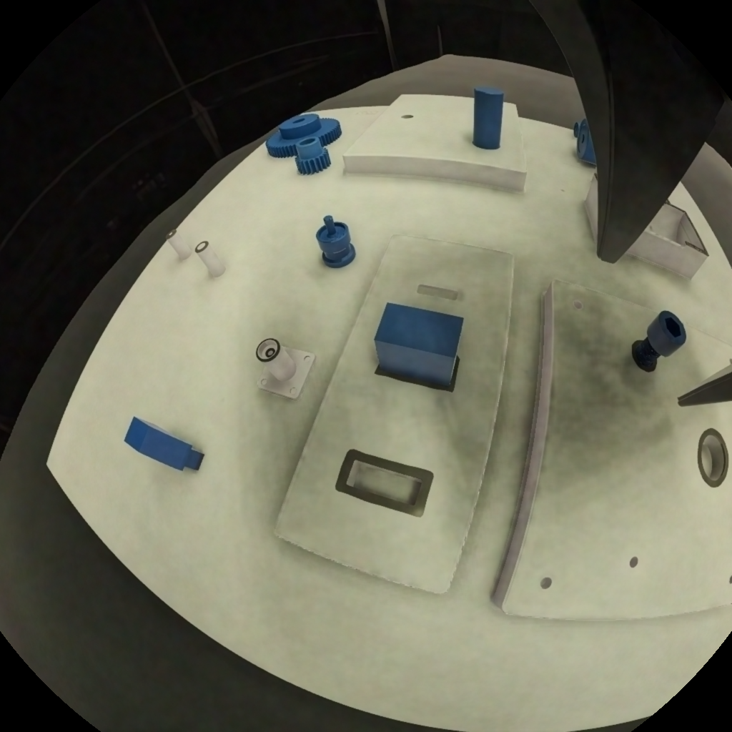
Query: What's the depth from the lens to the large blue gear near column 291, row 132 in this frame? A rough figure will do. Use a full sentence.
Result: The large blue gear near column 291, row 132 has a depth from the camera of 19 cm.
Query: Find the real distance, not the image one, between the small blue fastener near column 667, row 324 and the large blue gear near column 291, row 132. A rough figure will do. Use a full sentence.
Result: Going straight from the small blue fastener near column 667, row 324 to the large blue gear near column 291, row 132 covers 25 cm.
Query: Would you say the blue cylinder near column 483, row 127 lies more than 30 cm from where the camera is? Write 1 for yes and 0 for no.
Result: 0
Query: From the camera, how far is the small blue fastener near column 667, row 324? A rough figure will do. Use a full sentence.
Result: The distance from the camera to the small blue fastener near column 667, row 324 is 7 cm.
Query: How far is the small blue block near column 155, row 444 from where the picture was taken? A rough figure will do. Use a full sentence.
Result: The small blue block near column 155, row 444 is at a depth of 8 cm.
